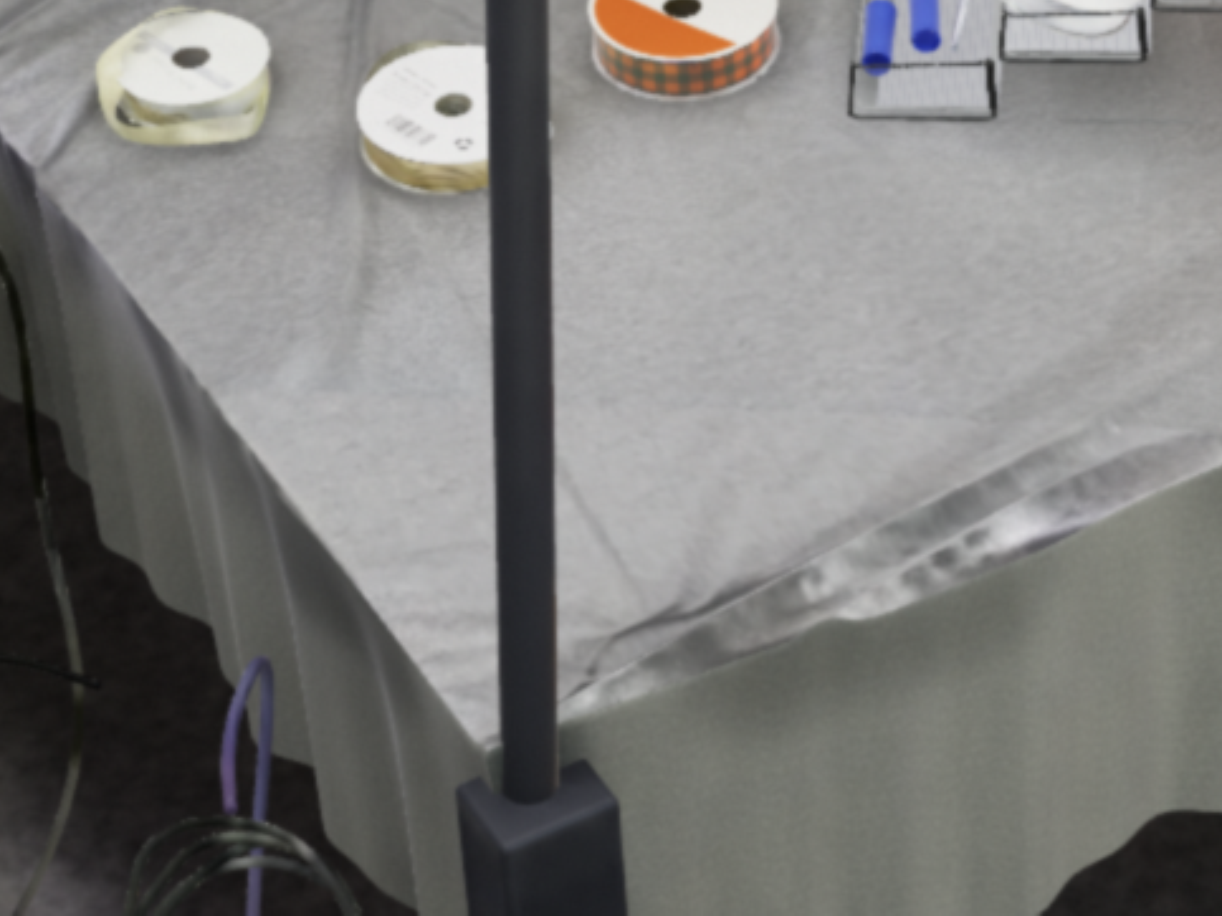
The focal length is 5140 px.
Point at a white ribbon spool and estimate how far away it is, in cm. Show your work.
Pixel: (228, 56)
Edges: (96, 75), (270, 75)
Size in the image = 270 - 96 = 174 px
Physical size ~ 9.0 cm
Distance from the camera = focal length * physical size / size in the image = 5140 * 9.0 / 174 = 265.9 cm
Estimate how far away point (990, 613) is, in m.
2.39
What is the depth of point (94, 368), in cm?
268.2
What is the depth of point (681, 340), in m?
2.52
